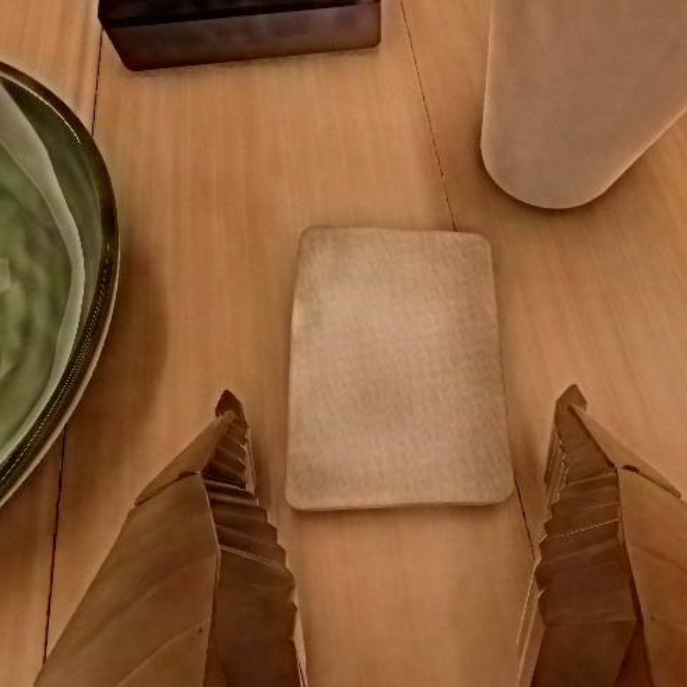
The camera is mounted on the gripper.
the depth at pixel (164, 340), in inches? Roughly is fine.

Pixel (164, 340) sits about 8 inches away.

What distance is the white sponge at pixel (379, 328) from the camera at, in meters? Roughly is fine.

Roughly 0.16 meters.

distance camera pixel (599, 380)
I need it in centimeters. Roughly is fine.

Roughly 17 centimeters from the viewpoint.

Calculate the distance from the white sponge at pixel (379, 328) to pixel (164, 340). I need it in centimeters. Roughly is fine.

About 9 centimeters.

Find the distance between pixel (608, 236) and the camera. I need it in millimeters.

The depth is 195 millimeters.

